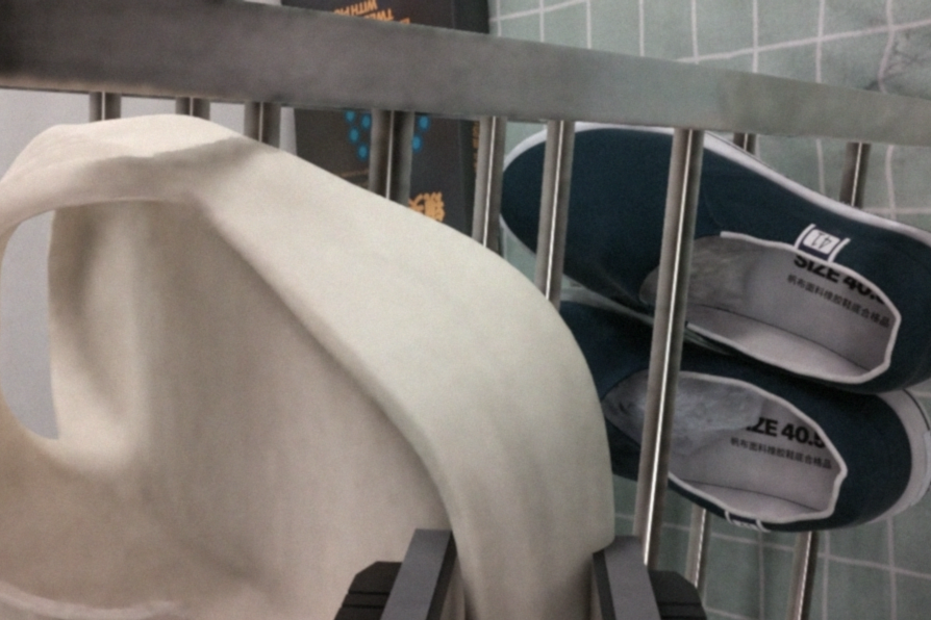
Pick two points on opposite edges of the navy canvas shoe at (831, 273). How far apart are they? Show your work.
Actual size ≈ 8.3 cm
Opposite edges: (786, 374), (861, 209)
Size in the image = sqrt((861 - 786)^2 + (374 - 209)^2) = 181 px
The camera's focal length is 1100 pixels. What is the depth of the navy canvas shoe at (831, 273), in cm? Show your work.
Depth = focal length * actual size / size in the image = 1100 * 8.3 / 181 = 50.4 cm
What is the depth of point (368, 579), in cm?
14.4
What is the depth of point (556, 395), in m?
0.147
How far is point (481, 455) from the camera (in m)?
0.139
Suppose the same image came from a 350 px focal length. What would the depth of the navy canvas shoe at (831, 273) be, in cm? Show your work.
Depth = focal length * actual size / size in the image = 350 * 8.3 / 181 = 16.0 cm
